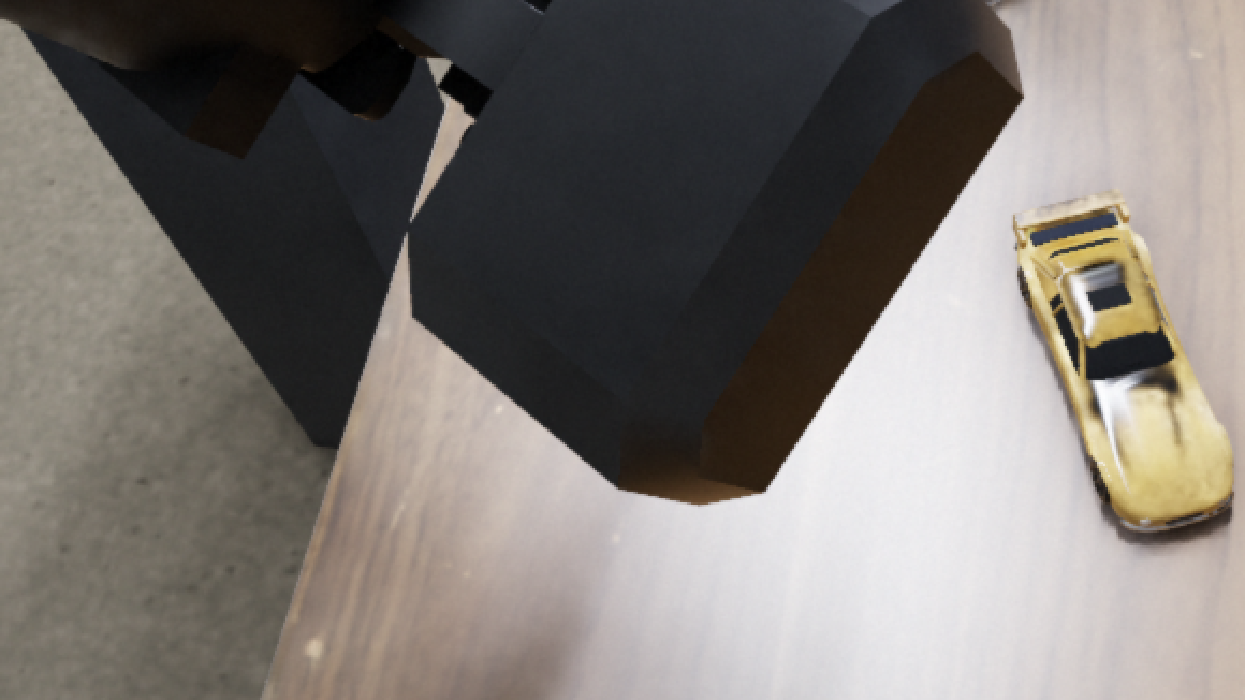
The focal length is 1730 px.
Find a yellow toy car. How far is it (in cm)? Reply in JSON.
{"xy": [1140, 447], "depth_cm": 36.9}
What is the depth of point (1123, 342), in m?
0.377
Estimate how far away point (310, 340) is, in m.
1.196
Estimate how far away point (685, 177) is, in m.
0.168
